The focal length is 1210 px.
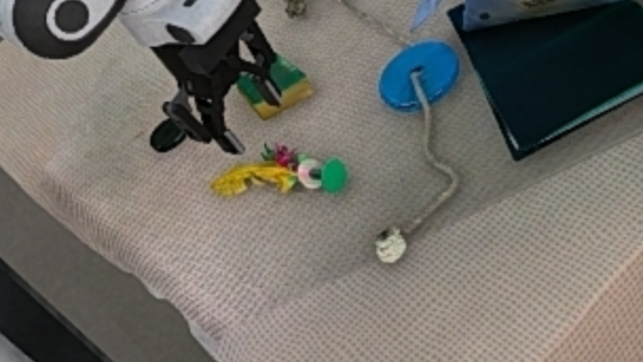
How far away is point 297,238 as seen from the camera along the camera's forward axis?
1389mm

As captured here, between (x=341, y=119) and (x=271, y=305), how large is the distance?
275 millimetres

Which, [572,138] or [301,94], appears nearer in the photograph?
[572,138]

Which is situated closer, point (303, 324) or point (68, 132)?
point (303, 324)

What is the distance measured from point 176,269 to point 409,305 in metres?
0.344

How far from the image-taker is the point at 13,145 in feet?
6.040

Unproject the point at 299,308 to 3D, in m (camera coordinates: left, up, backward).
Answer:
(0.023, -0.137, -1.313)

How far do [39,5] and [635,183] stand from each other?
0.594 meters

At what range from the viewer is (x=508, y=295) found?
1179 mm

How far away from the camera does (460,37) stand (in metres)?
1.461

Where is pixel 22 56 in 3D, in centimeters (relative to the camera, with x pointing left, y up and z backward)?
(48.7, 20.4, -201.6)

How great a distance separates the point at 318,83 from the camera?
1.566 m

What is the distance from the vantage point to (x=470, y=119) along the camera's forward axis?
54.15 inches

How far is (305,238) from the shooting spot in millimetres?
1382

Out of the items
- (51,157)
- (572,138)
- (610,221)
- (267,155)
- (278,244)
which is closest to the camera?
(610,221)

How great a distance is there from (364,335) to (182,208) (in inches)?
15.13

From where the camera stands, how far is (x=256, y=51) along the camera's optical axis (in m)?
1.317
